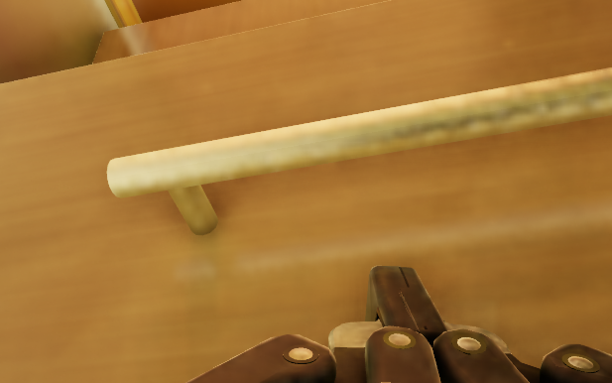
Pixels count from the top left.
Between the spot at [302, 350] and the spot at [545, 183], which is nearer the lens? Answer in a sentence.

The spot at [302, 350] is nearer.

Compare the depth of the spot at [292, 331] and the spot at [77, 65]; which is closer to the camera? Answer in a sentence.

That would be the spot at [292, 331].

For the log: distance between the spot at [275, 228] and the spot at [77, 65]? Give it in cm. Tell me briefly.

Roughly 75.1 cm in a straight line.

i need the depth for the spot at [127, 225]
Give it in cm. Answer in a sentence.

Its depth is about 23.2 cm.

